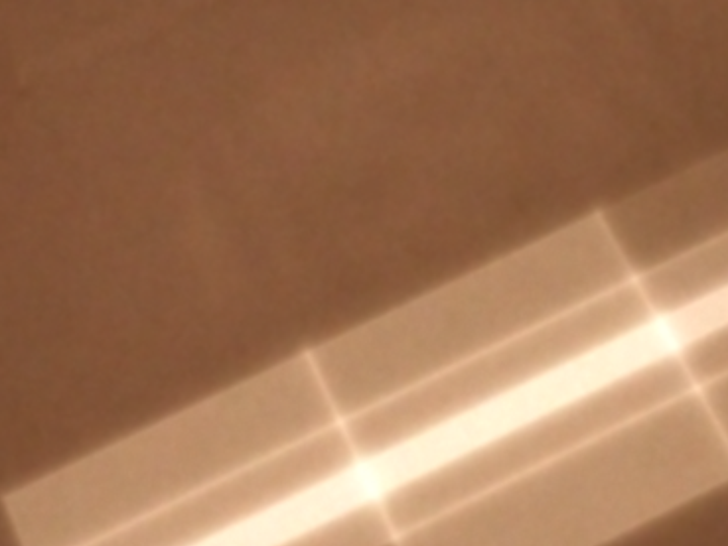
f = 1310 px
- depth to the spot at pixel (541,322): 0.224 meters
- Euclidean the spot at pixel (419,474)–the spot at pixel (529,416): 0.021 meters
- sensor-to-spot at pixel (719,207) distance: 0.228 meters
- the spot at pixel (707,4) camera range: 0.241 meters
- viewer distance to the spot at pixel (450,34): 0.243 meters
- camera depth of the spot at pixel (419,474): 0.218 meters
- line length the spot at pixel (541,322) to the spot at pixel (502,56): 0.051 meters
